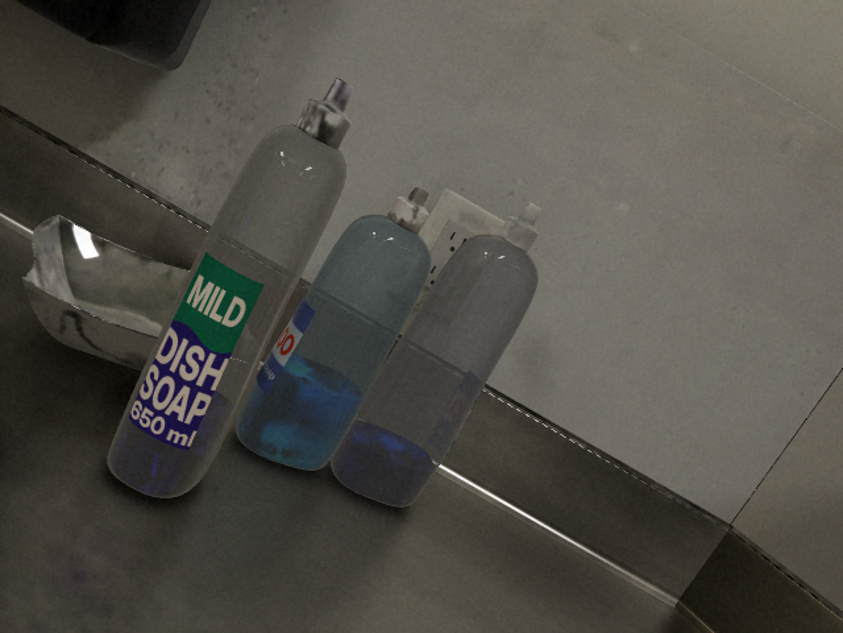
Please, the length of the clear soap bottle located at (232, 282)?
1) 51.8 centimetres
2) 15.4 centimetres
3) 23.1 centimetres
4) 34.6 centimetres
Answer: 3
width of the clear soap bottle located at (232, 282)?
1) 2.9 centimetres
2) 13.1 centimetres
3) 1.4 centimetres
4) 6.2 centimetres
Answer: 4
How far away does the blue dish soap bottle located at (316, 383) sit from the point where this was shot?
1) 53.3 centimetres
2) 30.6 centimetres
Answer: 1
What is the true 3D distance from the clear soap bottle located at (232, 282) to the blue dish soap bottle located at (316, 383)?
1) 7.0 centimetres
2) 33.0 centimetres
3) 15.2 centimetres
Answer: 3
